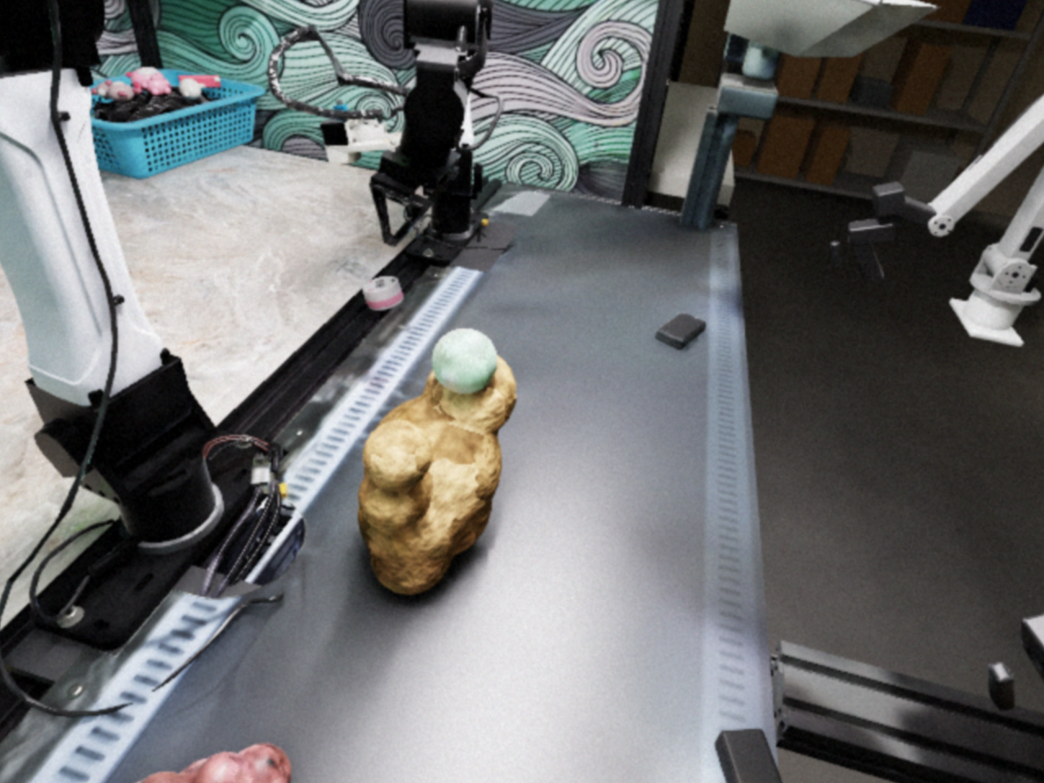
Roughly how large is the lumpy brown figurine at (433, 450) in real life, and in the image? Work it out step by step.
Real size ≈ 19.2 cm
Edge pixels: (404, 593), (459, 328)
Size in pixels = √((459 − 404)² + (593 − 328)²) = 271 px
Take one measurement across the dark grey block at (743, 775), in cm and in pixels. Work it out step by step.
Real size ≈ 3.2 cm
Edge pixels: (725, 781), (775, 765)
Size in pixels = √((775 − 725)² + (781 − 765)²) = 52 px
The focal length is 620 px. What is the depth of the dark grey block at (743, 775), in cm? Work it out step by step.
Depth = focal length × real size ÷ size in pixels = 620 × 3.2 ÷ 52 = 38.2 cm
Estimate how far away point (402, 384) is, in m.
0.676
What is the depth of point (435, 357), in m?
0.426
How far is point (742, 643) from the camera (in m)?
0.464
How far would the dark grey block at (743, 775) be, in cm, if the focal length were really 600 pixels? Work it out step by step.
Depth = focal length × real size ÷ size in pixels = 600 × 3.2 ÷ 52 = 36.9 cm
